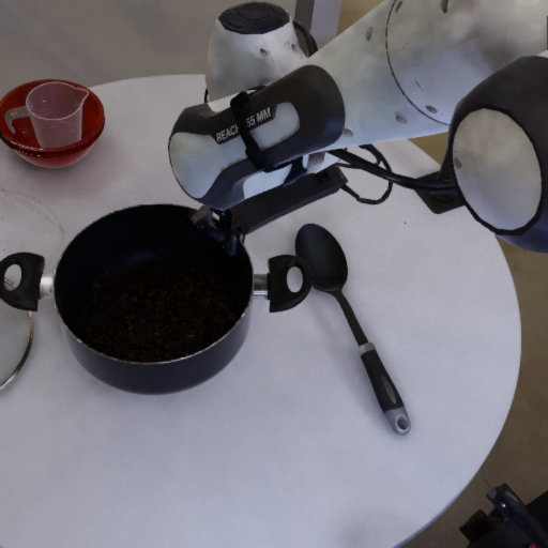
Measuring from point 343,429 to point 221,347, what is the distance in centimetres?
20.6

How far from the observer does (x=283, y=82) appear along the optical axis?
63.5cm

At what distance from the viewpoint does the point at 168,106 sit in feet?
4.67

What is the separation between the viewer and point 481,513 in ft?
3.26

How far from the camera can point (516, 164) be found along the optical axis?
16.74 inches

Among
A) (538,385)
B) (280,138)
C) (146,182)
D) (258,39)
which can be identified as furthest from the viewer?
(538,385)

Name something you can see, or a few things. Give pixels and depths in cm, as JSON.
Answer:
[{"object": "black pot", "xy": [145, 231], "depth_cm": 112.8}, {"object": "black spoon", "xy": [330, 250], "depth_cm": 122.6}, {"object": "red bowl", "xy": [47, 162], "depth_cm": 126.5}, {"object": "clear plastic cup", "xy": [51, 105], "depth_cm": 130.6}, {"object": "coffee beans", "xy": [163, 269], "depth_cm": 114.6}]

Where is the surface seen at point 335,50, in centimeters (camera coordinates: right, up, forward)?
(4.5, 16.3, 61.3)

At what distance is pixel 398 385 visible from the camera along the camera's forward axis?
1116 millimetres

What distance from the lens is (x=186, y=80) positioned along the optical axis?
1.47 m

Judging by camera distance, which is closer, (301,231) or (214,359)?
(214,359)

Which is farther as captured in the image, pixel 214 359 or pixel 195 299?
pixel 195 299

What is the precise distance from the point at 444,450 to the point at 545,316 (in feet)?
3.88

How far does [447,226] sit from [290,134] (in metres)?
0.71

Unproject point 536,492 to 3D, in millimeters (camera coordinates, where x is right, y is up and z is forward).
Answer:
(575, -479, 1832)

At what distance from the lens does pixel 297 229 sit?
1.27 m

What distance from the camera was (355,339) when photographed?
112.9 cm

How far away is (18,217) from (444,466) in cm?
70.2
